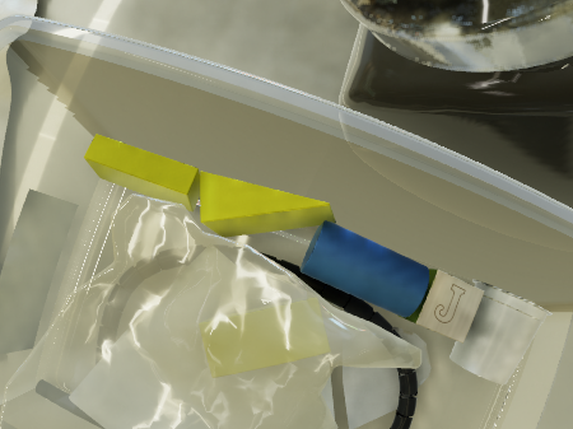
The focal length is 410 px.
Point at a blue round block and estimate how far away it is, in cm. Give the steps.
Location: (348, 271)
Edges: (309, 244), (424, 295)
Apparent size = √((424 - 309)² + (295 - 244)²) = 126 px
Physical size ≈ 6.1 cm
Depth = focal length × physical size / apparent size = 410 × 6.1 / 126 = 19.8 cm
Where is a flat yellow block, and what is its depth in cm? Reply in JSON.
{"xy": [125, 166], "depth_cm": 18.8}
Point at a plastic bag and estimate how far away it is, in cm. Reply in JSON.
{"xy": [133, 367], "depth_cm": 18.2}
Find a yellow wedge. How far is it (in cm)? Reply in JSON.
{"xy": [229, 214], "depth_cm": 18.3}
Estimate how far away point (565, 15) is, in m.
0.066
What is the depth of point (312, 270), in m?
0.190
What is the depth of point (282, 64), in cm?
23.9
